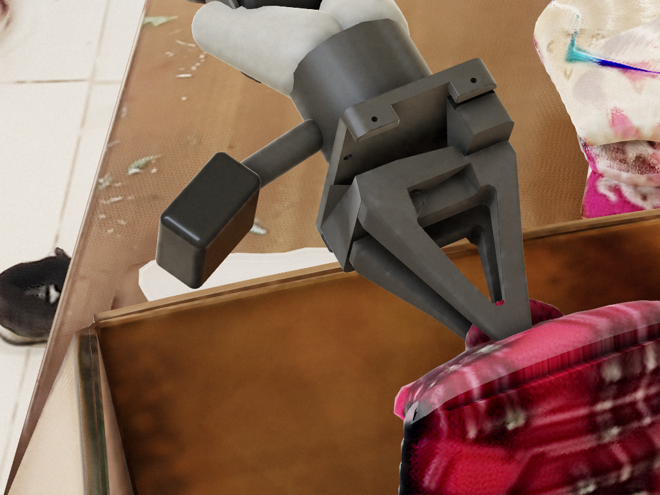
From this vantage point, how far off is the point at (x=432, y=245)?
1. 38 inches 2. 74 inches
1
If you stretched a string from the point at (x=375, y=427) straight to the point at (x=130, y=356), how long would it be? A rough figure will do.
5 inches
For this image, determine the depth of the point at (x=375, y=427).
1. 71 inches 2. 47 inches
2
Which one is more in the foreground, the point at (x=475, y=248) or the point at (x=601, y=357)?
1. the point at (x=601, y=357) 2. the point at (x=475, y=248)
1
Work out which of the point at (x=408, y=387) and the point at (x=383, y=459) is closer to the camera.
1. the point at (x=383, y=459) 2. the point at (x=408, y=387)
2
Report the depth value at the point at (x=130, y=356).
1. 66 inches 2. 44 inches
2
